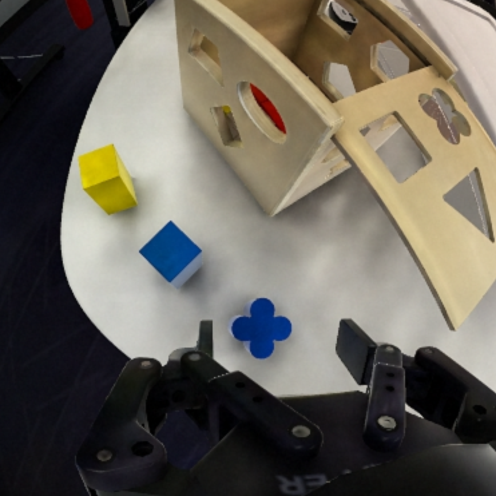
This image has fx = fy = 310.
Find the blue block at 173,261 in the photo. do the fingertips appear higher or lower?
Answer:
lower
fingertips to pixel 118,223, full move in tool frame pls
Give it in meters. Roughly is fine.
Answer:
0.12 m left, 0.05 m up and 0.10 m forward
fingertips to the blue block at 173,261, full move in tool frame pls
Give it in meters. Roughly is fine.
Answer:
0.06 m left, 0.03 m up and 0.03 m forward
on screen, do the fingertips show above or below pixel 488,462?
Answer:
above
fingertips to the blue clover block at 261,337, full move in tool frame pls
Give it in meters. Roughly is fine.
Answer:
0.00 m left, 0.02 m down and 0.03 m forward
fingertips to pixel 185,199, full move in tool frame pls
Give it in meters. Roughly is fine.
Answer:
0.06 m left, 0.07 m up and 0.11 m forward
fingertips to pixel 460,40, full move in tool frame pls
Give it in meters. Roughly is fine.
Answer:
0.21 m right, 0.26 m up and 0.07 m forward
